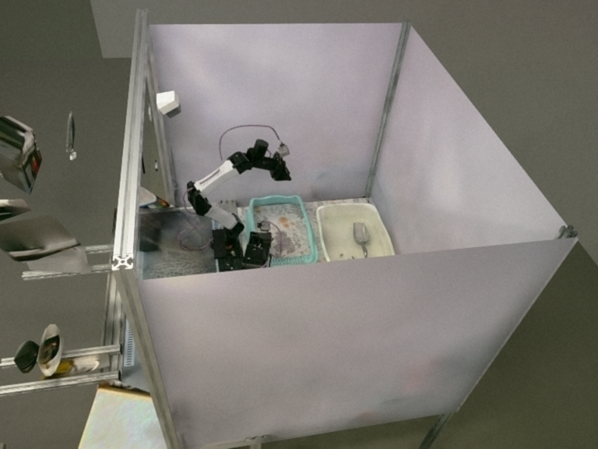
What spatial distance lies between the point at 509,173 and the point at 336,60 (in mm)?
982

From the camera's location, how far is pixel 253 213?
246.1cm

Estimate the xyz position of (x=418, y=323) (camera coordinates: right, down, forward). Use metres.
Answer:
(0.338, 0.281, 1.395)

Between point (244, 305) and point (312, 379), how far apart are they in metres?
0.477

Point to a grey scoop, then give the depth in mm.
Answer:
(358, 228), 2495 mm

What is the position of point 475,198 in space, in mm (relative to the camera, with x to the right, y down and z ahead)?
(601, -89, 1678)

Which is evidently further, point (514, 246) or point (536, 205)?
point (536, 205)

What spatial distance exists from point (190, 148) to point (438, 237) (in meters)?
1.200

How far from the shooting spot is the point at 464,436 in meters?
2.581

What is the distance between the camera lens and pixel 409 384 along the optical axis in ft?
5.521

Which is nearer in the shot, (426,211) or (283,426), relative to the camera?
(283,426)

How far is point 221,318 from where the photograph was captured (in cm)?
119.6

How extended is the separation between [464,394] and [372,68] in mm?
1407

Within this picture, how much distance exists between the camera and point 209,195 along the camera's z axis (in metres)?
2.553

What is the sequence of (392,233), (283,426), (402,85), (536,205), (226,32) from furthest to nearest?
(392,233)
(402,85)
(226,32)
(283,426)
(536,205)

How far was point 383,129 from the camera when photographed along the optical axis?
242.9 cm

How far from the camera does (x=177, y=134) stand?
7.403 ft

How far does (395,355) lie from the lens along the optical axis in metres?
1.510
